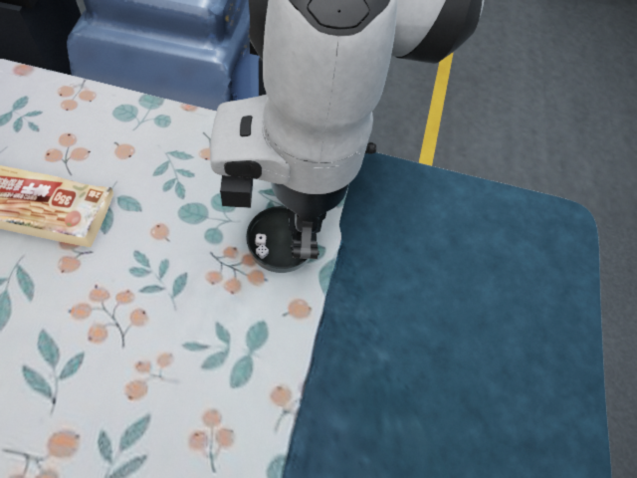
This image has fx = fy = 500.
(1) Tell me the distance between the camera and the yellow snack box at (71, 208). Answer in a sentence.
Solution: The yellow snack box at (71, 208) is at a depth of 579 millimeters.
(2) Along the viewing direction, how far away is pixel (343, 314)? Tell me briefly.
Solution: The image puts pixel (343, 314) at a depth of 582 millimeters.
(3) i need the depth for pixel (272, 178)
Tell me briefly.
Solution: Pixel (272, 178) sits 420 millimeters from the camera.
